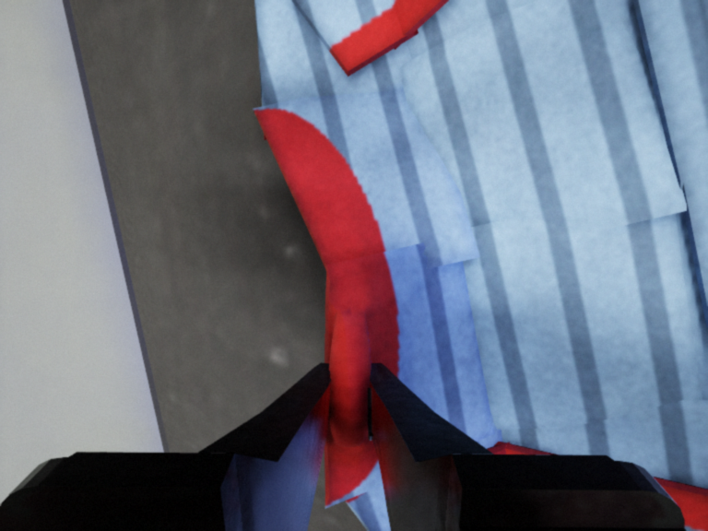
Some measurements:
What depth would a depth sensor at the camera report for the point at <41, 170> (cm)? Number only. 33.3
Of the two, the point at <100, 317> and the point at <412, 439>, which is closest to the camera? point at <412, 439>
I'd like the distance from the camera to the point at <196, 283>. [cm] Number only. 32.5
